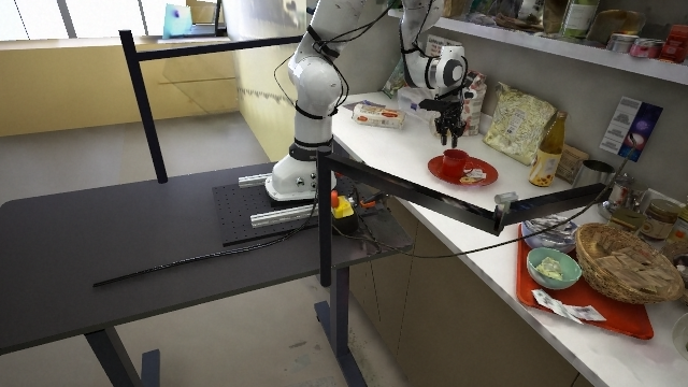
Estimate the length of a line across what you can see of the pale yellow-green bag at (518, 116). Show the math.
Real size ≈ 25.7 cm
Edges: (502, 153), (528, 93)
Size in the image = sqrt((528 - 502)^2 + (153 - 93)^2) = 65 px
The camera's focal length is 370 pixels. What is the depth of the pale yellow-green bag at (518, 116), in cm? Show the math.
Depth = focal length * real size / size in the image = 370 * 25.7 / 65 = 146.3 cm
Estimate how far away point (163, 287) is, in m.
0.864
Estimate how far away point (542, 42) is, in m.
1.205
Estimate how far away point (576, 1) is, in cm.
114.5
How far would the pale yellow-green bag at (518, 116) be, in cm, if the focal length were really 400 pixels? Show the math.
Depth = focal length * real size / size in the image = 400 * 25.7 / 65 = 158.2 cm
